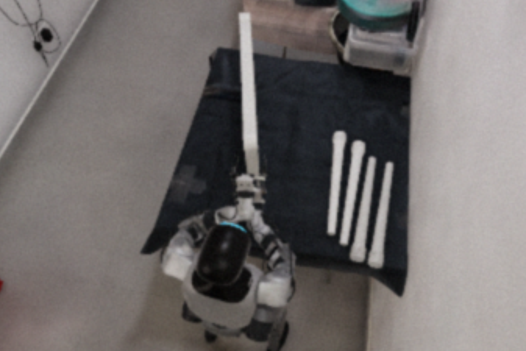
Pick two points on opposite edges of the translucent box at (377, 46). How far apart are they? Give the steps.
Actual span ~ 28.0 cm
Opposite edges: (349, 46), (418, 48)
Apparent span = sqrt((418 - 349)**2 + (48 - 46)**2) = 69 px
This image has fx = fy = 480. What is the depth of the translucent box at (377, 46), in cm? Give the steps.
Depth = focal length * actual span / apparent span = 480 * 28.0 / 69 = 194.8 cm
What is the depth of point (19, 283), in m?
2.259
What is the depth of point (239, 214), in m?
1.436
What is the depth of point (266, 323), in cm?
160.0
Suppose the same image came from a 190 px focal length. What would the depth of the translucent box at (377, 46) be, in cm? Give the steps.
Depth = focal length * actual span / apparent span = 190 * 28.0 / 69 = 77.1 cm
